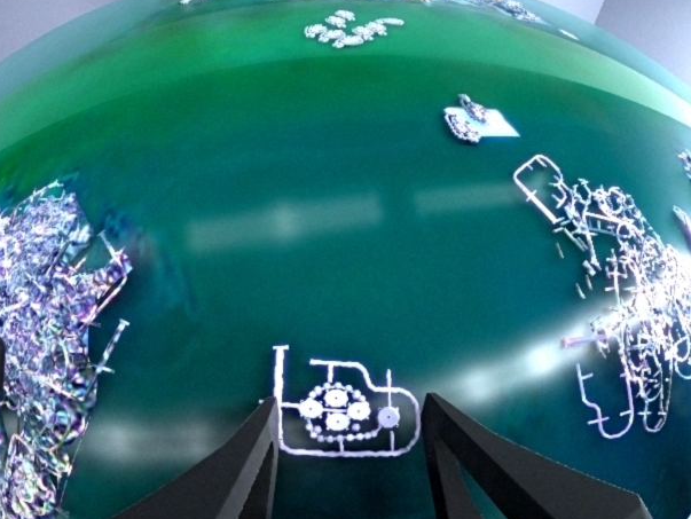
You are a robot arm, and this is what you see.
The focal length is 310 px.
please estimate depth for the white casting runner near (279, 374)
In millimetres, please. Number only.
104
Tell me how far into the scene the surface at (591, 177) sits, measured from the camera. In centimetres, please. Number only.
18.5
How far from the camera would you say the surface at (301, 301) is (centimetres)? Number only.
12.4
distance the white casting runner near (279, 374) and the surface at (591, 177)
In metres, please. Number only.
0.250
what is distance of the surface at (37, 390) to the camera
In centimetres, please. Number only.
7.2
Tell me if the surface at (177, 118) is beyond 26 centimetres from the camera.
no
